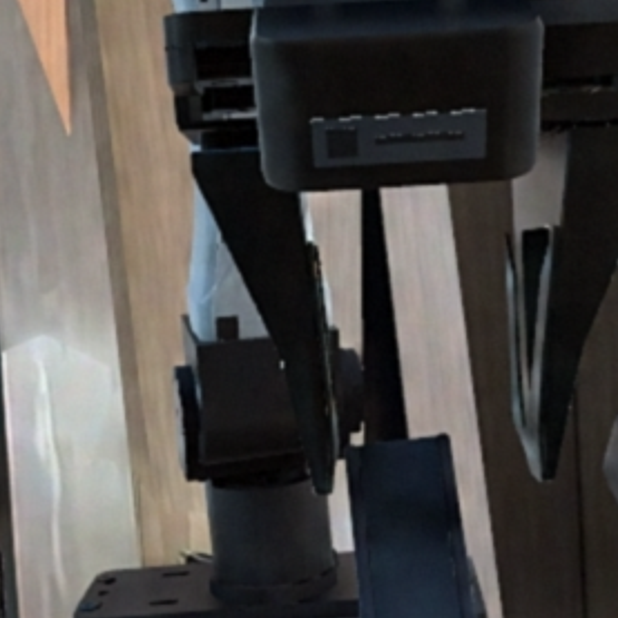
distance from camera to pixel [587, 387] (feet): 6.7
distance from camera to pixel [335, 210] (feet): 4.8
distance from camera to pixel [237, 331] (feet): 1.7
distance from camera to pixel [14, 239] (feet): 4.1
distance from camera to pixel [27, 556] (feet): 3.7
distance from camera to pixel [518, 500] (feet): 6.8
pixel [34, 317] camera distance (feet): 4.0
